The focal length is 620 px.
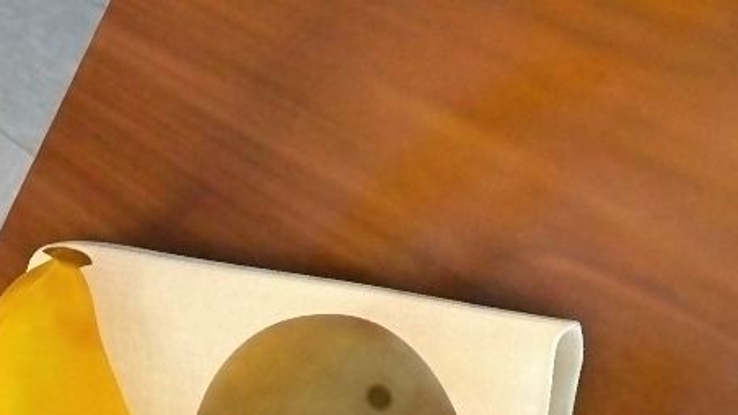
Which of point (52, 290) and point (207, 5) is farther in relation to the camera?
point (207, 5)

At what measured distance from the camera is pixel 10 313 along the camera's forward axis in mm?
112

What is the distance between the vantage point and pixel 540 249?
0.362ft

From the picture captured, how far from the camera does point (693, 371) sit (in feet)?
0.328

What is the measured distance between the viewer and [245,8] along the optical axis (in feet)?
0.456

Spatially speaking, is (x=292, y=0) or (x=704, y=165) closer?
(x=704, y=165)

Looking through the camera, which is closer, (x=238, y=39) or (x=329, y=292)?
(x=329, y=292)

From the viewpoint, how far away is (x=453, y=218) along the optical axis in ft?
0.381

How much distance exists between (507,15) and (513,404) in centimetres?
7.1

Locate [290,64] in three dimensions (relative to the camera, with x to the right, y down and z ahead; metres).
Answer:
(-0.017, -0.031, 0.133)

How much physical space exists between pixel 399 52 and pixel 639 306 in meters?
0.065

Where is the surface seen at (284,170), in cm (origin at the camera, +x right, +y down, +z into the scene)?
(-1.8, -0.8, 12.9)

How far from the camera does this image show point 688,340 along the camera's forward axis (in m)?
0.101

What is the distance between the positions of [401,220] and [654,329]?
47 millimetres

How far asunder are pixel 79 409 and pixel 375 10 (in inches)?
3.77

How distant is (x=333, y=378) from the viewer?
2.75 inches

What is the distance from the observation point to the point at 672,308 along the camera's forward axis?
102 millimetres

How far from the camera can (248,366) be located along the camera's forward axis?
73 millimetres

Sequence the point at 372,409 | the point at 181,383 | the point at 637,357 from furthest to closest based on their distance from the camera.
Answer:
the point at 181,383, the point at 637,357, the point at 372,409

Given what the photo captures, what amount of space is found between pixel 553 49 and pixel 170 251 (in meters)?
0.089

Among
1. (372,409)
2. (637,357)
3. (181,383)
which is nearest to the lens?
(372,409)

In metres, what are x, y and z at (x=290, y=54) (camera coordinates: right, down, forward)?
(-0.017, -0.033, 0.133)
